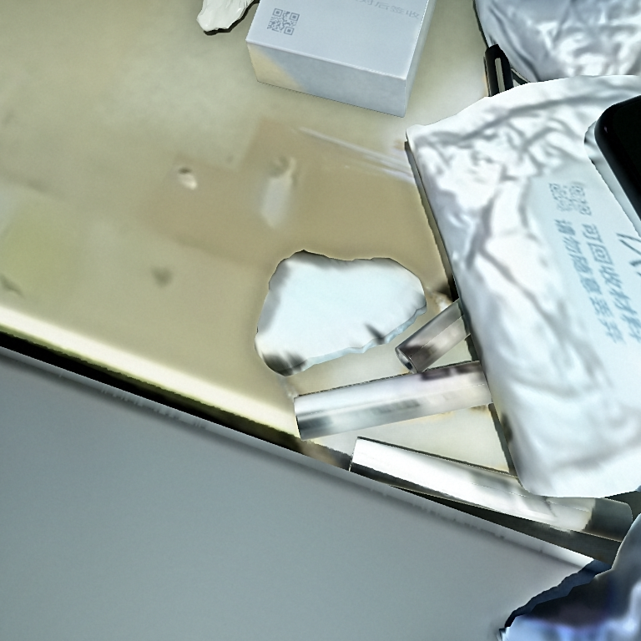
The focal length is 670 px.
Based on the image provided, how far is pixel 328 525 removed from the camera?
0.214 m

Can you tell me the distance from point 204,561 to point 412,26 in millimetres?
224

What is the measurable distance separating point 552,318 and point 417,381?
0.052m

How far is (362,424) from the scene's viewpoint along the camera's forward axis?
0.243m

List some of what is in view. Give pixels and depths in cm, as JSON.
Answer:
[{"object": "white irregular slab", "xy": [300, 315], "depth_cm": 25.7}, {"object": "black pen", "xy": [496, 59], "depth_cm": 29.3}, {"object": "short grey cylinder", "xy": [436, 336], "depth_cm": 25.4}]

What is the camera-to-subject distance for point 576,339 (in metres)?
0.226

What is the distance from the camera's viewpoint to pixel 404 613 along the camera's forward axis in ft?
0.678

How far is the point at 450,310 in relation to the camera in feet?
0.852

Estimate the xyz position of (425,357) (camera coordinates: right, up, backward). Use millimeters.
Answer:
(40, -14, -253)

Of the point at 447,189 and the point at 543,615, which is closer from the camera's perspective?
the point at 543,615

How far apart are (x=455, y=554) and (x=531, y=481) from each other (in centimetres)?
4.0

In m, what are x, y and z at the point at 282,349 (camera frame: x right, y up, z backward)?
(-0.014, -0.011, -0.254)

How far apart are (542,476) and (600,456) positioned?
20mm

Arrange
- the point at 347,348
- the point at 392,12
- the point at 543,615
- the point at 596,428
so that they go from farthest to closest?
the point at 392,12 > the point at 347,348 > the point at 596,428 > the point at 543,615

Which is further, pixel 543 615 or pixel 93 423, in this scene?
pixel 93 423

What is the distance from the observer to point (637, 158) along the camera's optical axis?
0.218 m

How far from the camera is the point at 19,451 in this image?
8.62 inches

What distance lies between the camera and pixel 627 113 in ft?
0.731
